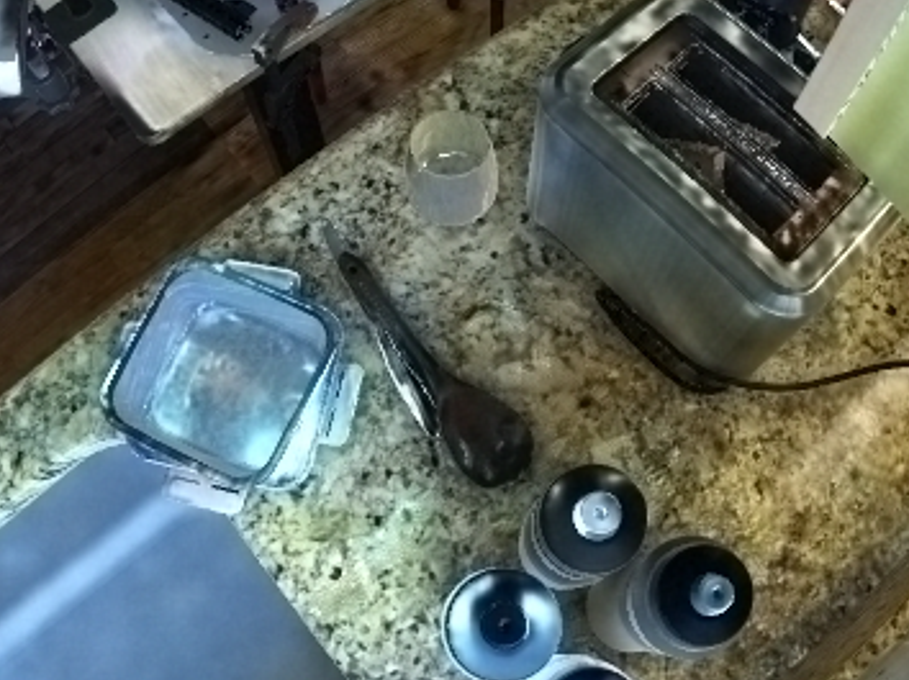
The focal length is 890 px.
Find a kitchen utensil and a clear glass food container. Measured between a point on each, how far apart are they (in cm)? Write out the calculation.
Kitchen utensil: at (499, 432), depth ≈ 74.0 cm
Clear glass food container: at (183, 363), depth ≈ 76.6 cm
Offset across the image ≈ 27.9 cm
Depth offset = 76.6 − 74.0 = 2.6 cm
Straight-line distance = √(offset across the image² + depth offset²) = √(27.9² + 2.6²) = 28.0 cm
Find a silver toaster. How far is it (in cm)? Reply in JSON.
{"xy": [663, 50], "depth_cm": 60.8}
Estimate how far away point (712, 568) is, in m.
0.470
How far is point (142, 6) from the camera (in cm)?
99.3
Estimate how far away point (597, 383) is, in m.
0.746
